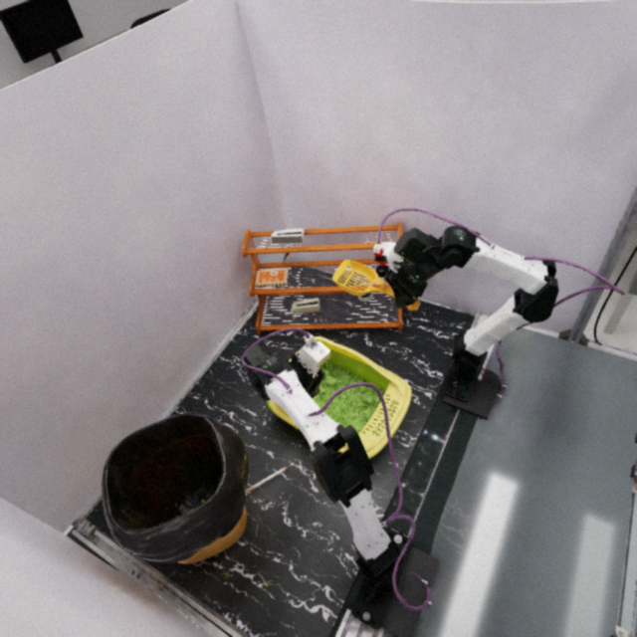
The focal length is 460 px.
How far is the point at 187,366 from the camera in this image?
1.47 m

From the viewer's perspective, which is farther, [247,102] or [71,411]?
[247,102]

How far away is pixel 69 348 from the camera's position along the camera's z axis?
1.05 m

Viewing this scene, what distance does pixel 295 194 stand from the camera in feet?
5.33

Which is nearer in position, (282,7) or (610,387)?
(282,7)

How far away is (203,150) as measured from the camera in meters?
1.25

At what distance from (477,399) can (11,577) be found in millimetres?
1129

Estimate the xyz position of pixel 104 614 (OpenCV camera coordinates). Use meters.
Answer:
(-0.325, 0.448, 0.701)

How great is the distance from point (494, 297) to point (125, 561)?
4.235 ft

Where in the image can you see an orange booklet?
[273,276]

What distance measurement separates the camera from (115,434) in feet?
4.16

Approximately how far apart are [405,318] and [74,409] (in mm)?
1019

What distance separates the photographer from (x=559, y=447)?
3.993ft

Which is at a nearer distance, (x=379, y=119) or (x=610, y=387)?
(x=379, y=119)

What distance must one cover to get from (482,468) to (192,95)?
1205mm

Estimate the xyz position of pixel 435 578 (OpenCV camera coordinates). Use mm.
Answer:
(264, 587, 1045)

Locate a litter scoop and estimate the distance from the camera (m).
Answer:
(358, 267), 1.302 m

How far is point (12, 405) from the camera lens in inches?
38.37

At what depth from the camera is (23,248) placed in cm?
89.1

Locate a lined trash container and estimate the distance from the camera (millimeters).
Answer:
(185,457), 1155 millimeters
